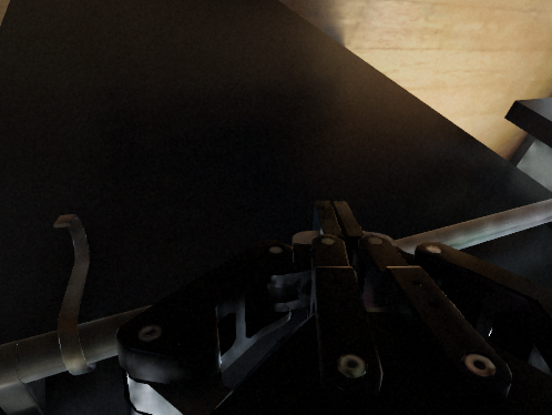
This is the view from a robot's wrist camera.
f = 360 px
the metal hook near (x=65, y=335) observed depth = 12 cm
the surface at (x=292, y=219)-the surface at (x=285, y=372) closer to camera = the surface at (x=285, y=372)
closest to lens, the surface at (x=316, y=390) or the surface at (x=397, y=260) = the surface at (x=316, y=390)
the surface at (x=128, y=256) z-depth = 19 cm
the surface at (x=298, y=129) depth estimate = 31 cm
